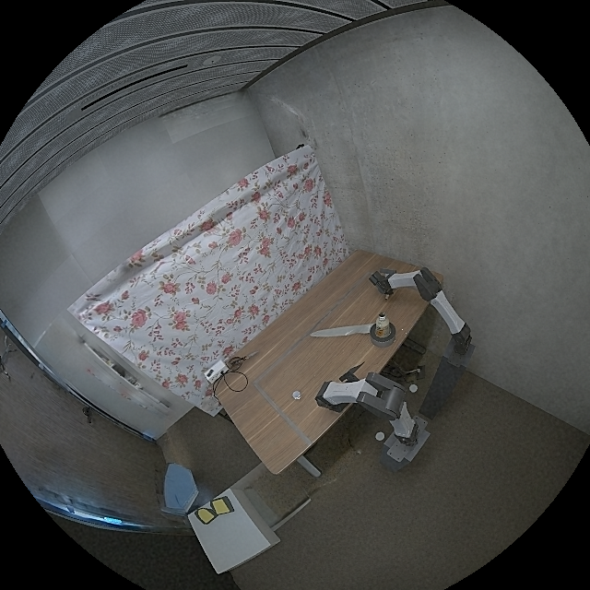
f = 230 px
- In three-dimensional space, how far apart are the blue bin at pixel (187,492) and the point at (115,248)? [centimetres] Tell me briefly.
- Straight line: 180 cm.
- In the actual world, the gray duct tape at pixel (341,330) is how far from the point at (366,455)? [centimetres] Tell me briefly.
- 104 cm or so.
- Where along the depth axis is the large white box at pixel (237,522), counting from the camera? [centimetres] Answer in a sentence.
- That's 100 cm.
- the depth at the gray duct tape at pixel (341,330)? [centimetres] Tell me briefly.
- Somewhere near 122 cm.
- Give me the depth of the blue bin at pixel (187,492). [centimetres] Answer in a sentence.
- The depth is 104 cm.
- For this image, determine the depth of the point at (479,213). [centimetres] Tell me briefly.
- 85 cm.
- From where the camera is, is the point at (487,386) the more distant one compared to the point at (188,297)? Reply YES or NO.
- YES
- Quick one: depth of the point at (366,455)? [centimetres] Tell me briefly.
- Maybe 134 cm.
